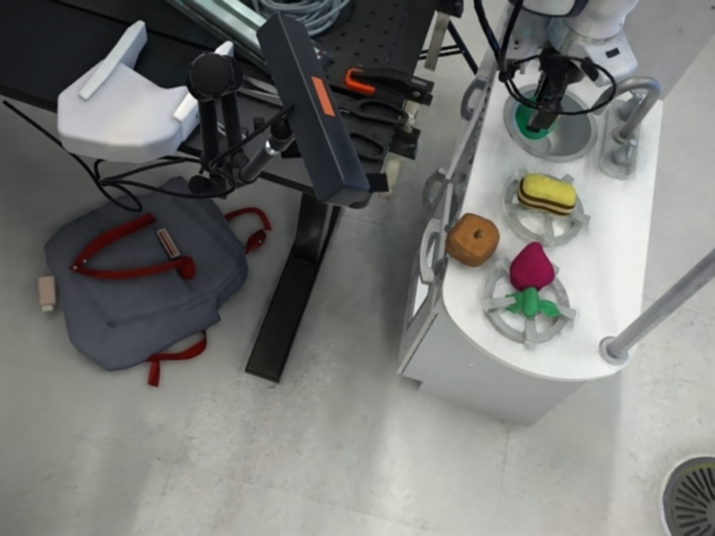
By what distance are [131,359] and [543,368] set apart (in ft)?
2.551

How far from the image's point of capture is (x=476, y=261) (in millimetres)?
1131

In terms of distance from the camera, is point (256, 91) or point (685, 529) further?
point (685, 529)

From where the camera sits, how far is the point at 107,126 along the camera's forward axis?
2.773 ft

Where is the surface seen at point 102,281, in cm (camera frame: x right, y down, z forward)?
(-48.3, 2.6, 147.2)

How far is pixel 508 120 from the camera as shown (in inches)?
51.37

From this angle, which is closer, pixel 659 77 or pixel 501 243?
pixel 501 243

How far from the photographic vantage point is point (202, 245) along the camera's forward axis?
1.544 meters

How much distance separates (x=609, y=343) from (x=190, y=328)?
0.789m

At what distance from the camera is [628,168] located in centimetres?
128.0

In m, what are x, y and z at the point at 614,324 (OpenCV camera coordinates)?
(0.385, 0.084, 1.161)

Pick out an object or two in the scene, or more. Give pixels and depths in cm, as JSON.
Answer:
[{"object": "black scissors", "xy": [354, 109], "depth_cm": 93.9}, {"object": "pink plush beet", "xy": [528, 274], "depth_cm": 111.8}, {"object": "brown plush toy", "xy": [465, 245], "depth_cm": 112.1}, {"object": "toy oven door", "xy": [416, 294], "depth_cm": 149.2}, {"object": "backpack", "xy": [118, 289], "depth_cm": 146.8}, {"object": "grey tap spout", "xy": [640, 85], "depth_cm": 117.0}]

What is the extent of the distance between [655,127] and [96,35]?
0.932 meters

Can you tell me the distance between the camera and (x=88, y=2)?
959 mm

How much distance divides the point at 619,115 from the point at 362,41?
22.00 inches

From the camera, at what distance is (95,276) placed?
1461 millimetres

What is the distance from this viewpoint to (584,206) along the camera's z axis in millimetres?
1252

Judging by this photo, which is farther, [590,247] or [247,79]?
[590,247]
